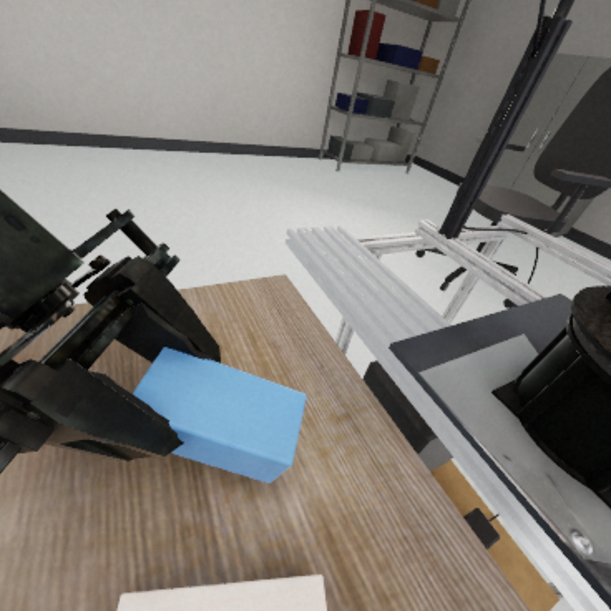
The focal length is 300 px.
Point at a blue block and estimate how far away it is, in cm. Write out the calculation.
Pixel: (246, 419)
Edge pixels: (136, 389), (296, 439)
Apparent size = √((296 - 136)² + (439 - 389)²) = 168 px
Actual size ≈ 6.1 cm
Depth = focal length × actual size / apparent size = 300 × 6.1 / 168 = 10.9 cm
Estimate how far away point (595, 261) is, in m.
0.443
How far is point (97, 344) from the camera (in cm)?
9.6
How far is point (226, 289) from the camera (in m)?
0.245
